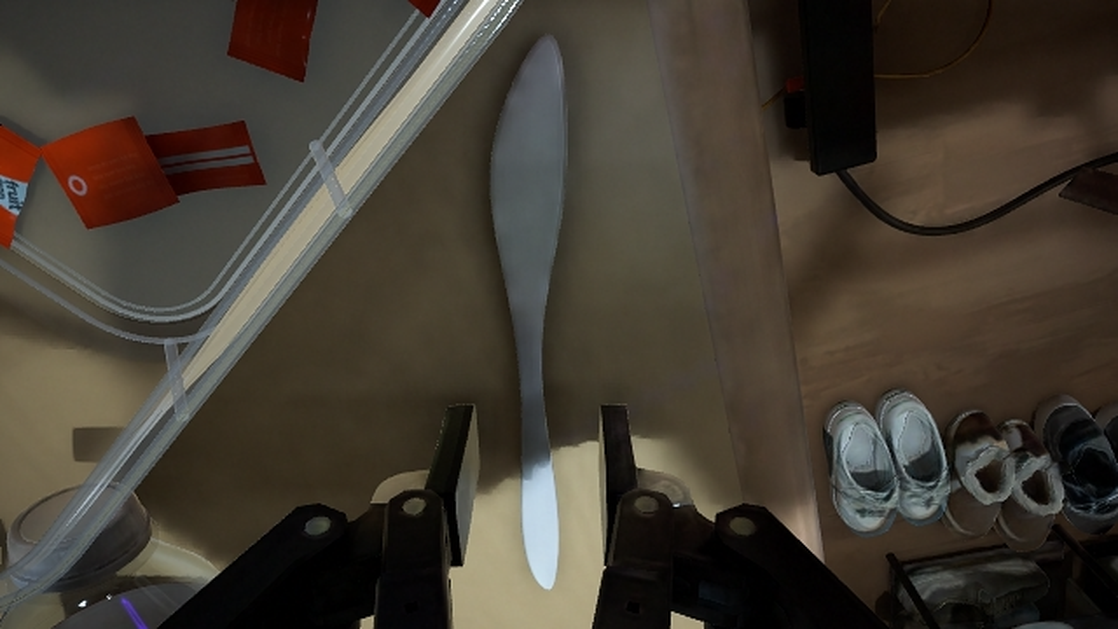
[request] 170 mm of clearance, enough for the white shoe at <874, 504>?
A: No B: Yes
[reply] B
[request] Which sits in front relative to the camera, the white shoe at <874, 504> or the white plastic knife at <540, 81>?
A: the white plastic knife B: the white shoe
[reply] A
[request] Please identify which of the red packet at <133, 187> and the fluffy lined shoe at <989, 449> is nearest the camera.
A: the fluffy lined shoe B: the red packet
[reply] B
